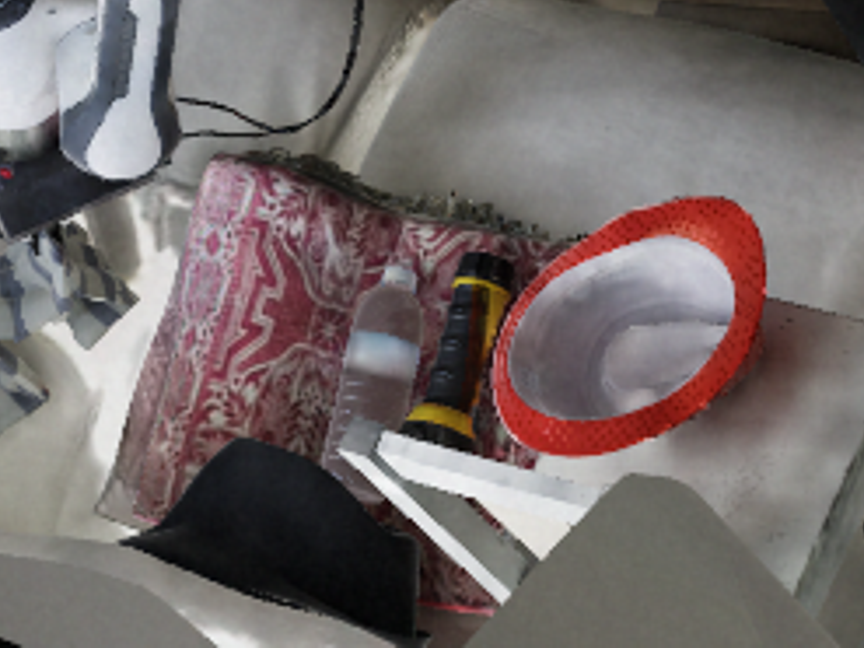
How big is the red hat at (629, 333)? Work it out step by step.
True span ≈ 25.4 cm
Opposite edges: (500, 420), (762, 246)
Span in the image = sqrt((762 - 500)^2 + (420 - 246)^2) = 315 px
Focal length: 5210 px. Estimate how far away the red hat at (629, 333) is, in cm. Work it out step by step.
Distance from the camera = focal length * true span / span in the image = 5210 * 25.4 / 315 = 420.1 cm
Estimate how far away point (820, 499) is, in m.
3.965
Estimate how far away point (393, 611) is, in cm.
424.2
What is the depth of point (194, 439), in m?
4.379
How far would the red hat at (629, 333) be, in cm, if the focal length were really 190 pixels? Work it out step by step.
Distance from the camera = focal length * true span / span in the image = 190 * 25.4 / 315 = 15.3 cm
